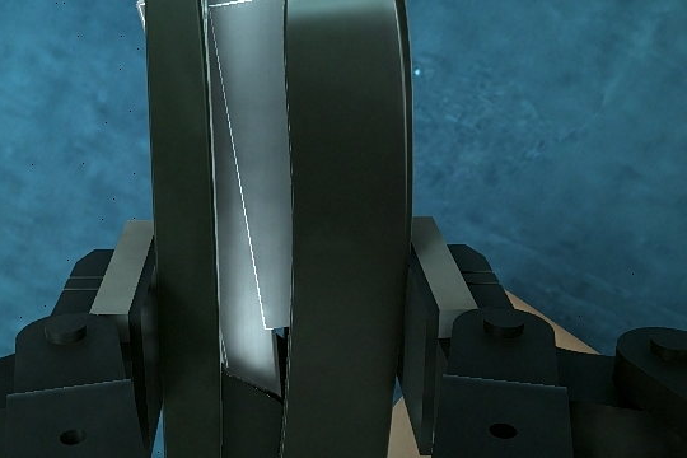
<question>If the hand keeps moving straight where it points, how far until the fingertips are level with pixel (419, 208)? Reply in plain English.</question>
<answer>Counting only the direction the gripper points, pixel (419, 208) is ahead of the jaw tips by 21.0 centimetres.</answer>
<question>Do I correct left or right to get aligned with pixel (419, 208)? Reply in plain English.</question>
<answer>For alignment with pixel (419, 208), the direction of travel is right.</answer>
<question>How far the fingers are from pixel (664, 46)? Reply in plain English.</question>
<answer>The gap between the jaw tips and pixel (664, 46) is about 24.7 centimetres.</answer>
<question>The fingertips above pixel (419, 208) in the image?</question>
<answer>No.</answer>
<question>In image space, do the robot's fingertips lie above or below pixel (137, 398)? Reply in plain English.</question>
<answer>In the image, the robot's fingertips are above pixel (137, 398).</answer>
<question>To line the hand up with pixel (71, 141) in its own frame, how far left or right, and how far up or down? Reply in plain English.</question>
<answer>The alignment correction needed for pixel (71, 141) in the gripper frame is 8.0 centimetres left and 4.3 centimetres down.</answer>
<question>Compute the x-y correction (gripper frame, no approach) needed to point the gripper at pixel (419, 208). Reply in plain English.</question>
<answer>The in-plane displacement from the gripper axis to pixel (419, 208) amounts to 5.6 centimetres right and 6.5 centimetres down.</answer>
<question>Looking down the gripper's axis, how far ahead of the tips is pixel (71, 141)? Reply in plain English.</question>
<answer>Only counting the approach direction, pixel (71, 141) is forward of the fingertip plane by 22.6 centimetres.</answer>
